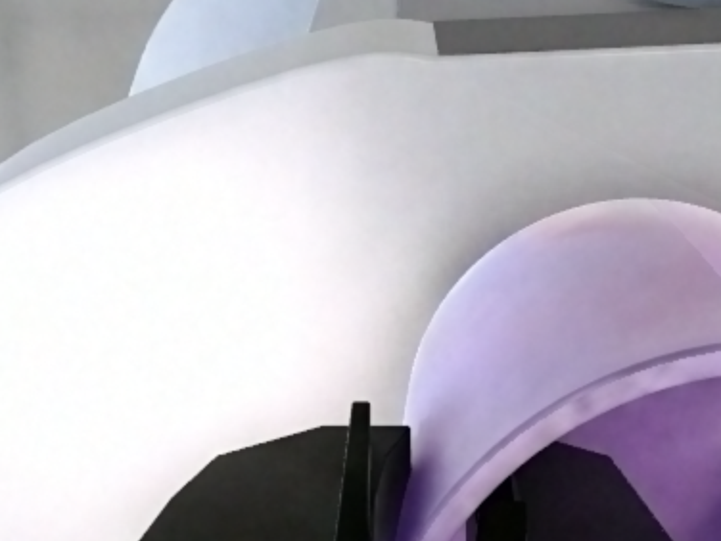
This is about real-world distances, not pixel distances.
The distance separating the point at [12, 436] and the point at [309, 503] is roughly 0.07 metres.
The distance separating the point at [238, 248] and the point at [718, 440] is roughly 0.05 metres.
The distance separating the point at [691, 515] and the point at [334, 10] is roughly 0.09 metres.
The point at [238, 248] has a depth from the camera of 0.15 metres.
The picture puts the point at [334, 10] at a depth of 0.19 metres.
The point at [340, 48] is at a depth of 0.14 metres.
